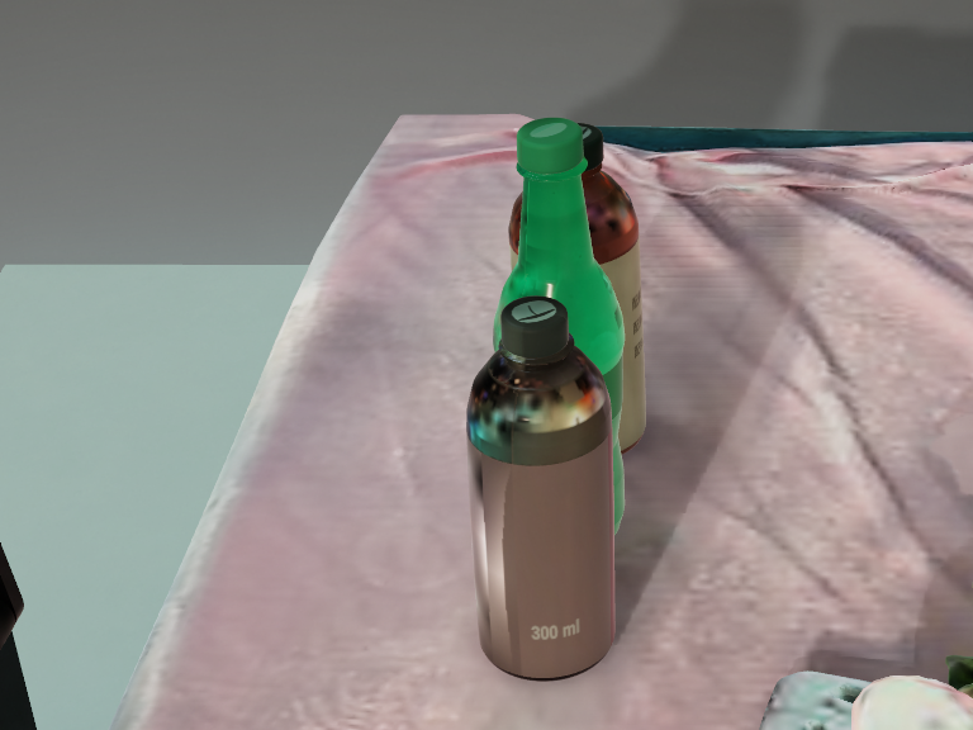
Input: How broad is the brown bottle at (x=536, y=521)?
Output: Around 2.5 inches
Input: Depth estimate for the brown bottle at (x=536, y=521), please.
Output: Around 34.5 inches
